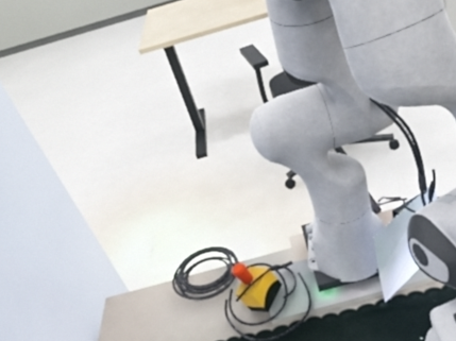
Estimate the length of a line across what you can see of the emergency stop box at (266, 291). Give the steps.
True span ≈ 8.3 cm
Edge pixels: (249, 309), (278, 280)
Apparent span = √((278 - 249)² + (309 - 280)²) = 41 px
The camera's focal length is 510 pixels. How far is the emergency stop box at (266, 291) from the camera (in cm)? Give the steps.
Distance from the camera = focal length × true span / apparent span = 510 × 8.3 / 41 = 103.2 cm
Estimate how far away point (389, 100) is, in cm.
54.5
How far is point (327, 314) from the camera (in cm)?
100.7
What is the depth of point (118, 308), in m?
1.168
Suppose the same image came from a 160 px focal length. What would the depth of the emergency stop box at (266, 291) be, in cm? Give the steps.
Distance from the camera = focal length × true span / apparent span = 160 × 8.3 / 41 = 32.4 cm
